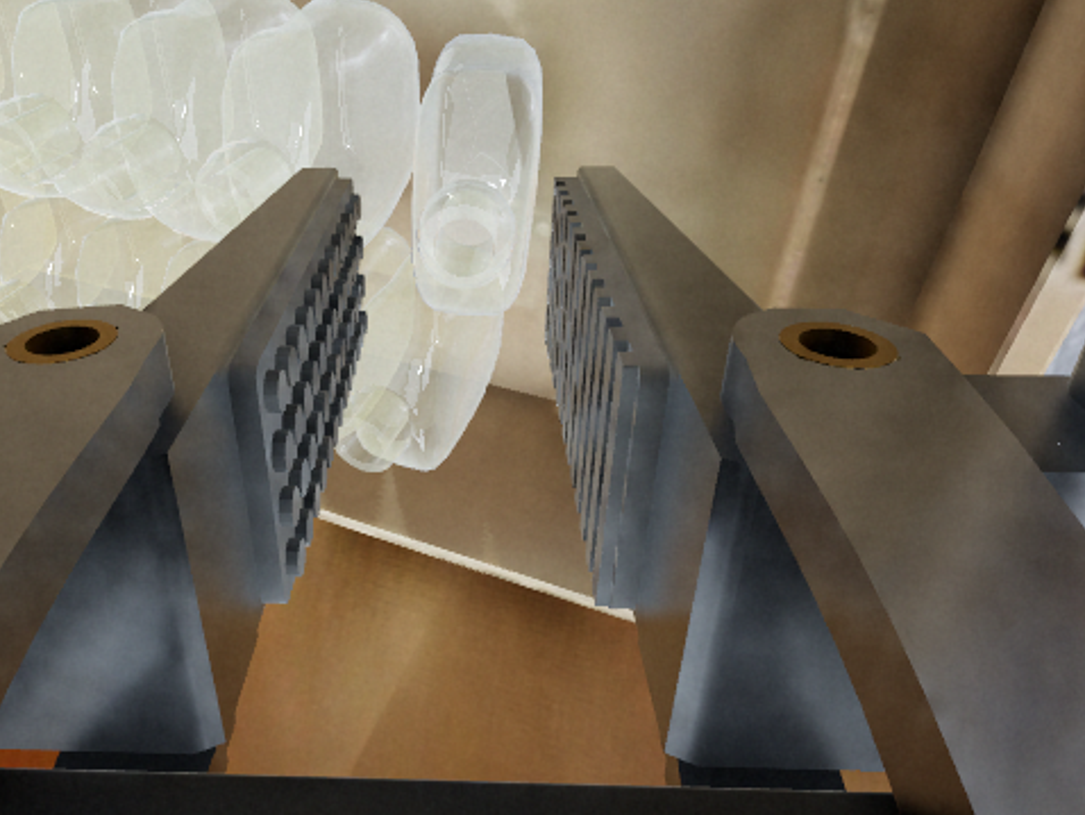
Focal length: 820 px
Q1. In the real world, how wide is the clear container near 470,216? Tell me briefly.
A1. Width-wise, the clear container near 470,216 comes in at 0.7 inches.

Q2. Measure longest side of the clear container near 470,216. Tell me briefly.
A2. The object referred to as the clear container near 470,216 is roughly 1.6 inches long.

